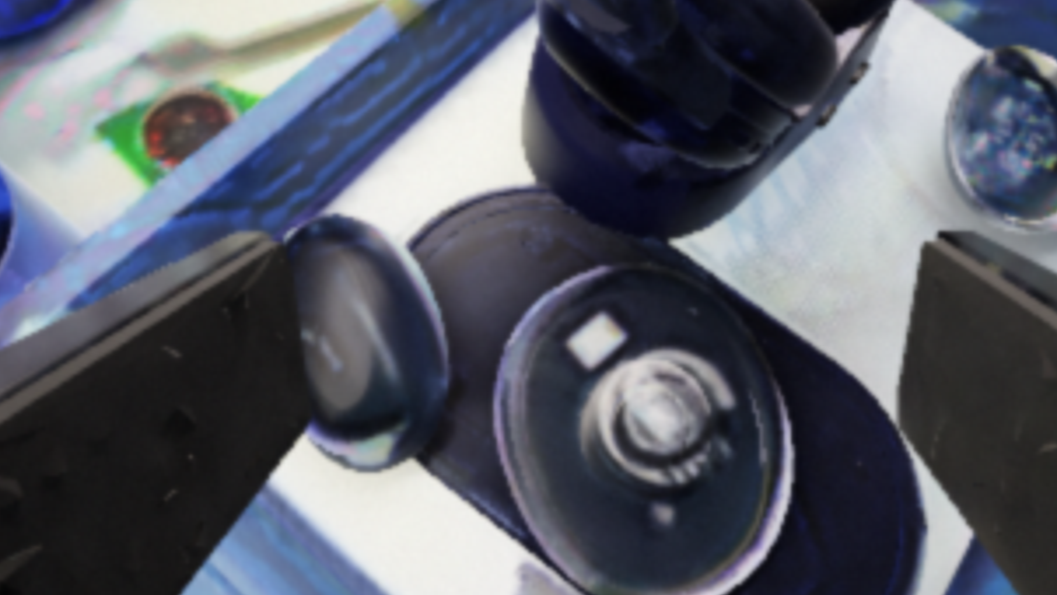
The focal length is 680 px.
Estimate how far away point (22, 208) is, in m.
0.184
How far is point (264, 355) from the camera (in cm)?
7.4
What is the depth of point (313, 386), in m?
0.178
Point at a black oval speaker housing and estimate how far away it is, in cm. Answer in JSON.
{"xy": [649, 379], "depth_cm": 19.3}
